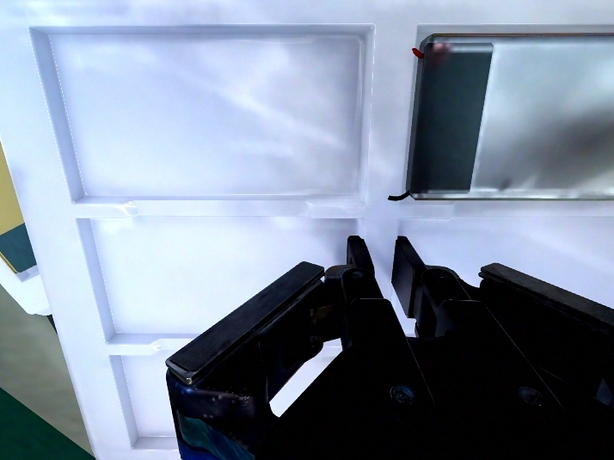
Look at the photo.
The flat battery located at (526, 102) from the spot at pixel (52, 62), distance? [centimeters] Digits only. 19.0
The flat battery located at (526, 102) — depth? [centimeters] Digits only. 13.6
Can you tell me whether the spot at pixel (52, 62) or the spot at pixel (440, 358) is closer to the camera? spot at pixel (440, 358)
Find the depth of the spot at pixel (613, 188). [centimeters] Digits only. 14.8
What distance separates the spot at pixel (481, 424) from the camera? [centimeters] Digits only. 7.2
